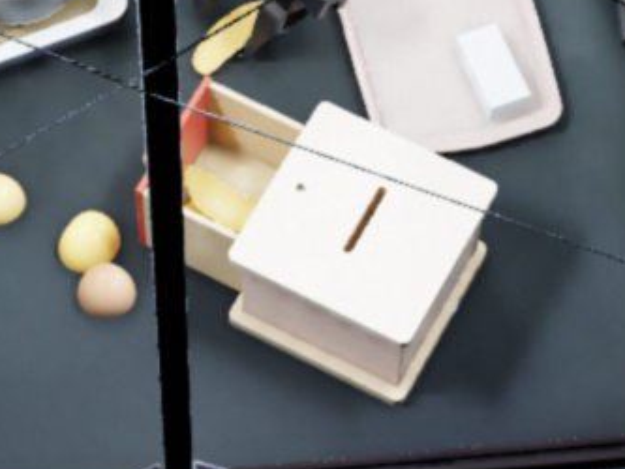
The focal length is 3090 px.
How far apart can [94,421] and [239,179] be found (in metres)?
0.222

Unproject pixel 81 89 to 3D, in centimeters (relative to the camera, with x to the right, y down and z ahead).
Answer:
(-18.1, -11.4, 242.5)

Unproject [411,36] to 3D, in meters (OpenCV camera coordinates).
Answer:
(0.079, -0.157, 2.449)

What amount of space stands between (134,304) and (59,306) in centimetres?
5.7

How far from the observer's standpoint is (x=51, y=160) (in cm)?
239.7

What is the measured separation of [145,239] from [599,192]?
0.355 metres

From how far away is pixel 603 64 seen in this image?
2445 mm

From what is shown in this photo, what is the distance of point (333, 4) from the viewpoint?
2366 mm

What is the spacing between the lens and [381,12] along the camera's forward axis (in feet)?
8.067

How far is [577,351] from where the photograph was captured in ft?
7.658

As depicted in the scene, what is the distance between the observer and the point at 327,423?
2304mm

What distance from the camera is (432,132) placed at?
241.2 cm

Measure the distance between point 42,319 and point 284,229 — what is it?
0.700 feet

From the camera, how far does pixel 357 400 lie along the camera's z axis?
2313 mm
